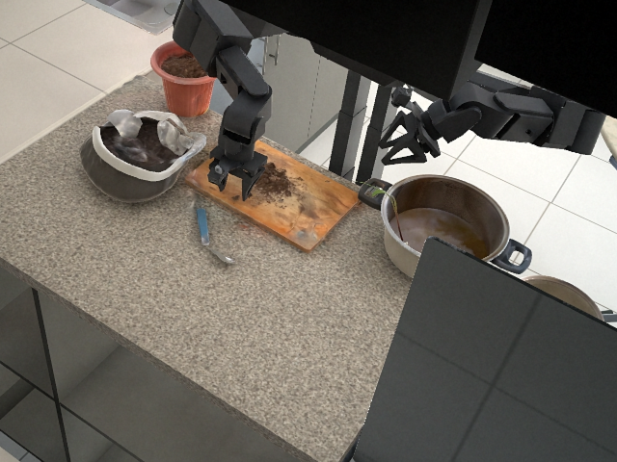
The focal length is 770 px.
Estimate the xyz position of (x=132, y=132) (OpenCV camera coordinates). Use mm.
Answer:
(-375, -210, 1636)

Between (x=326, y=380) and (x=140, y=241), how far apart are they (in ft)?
1.542

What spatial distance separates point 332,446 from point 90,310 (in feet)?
1.631

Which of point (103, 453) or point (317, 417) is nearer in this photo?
point (317, 417)

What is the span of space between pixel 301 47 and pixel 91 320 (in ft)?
5.186

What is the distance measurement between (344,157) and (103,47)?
724 millimetres

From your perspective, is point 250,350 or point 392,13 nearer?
point 392,13

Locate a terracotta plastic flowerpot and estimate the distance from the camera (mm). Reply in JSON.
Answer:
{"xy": [187, 97], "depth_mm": 1758}

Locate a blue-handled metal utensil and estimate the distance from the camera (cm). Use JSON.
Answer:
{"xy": [200, 217], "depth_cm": 156.6}

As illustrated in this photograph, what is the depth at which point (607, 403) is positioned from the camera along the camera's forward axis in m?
0.865

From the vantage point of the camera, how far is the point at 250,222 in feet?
5.228

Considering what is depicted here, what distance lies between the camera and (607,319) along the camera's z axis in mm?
2527

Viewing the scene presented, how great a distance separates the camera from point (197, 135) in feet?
5.331

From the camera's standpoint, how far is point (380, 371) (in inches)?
54.11

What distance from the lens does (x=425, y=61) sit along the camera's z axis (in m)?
0.707

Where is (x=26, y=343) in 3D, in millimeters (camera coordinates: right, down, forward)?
(-672, 268, 1825)

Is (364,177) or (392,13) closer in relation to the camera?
(392,13)

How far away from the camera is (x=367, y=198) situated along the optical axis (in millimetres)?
1561

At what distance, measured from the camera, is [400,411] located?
1085 mm
